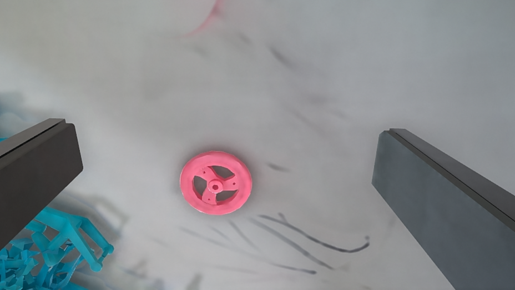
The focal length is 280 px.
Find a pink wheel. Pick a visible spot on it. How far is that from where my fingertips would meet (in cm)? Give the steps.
Where the fingertips would meet: at (227, 151), depth ~ 7.5 cm
Pink wheel: at (207, 206), depth ~ 12.0 cm
Forward = object depth - fingertip depth = 12.0 - 7.5 = 4.5 cm
Right of the fingertips ~ -1.1 cm
Down from the fingertips ~ 2.7 cm
Straight-line distance = sqrt(forward**2 + right**2 + down**2) = sqrt(4.5**2 + (-1.1)**2 + 2.7**2) = 5.4 cm
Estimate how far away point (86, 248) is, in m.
0.116
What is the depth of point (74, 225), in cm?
11.7
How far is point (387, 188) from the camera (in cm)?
6.9
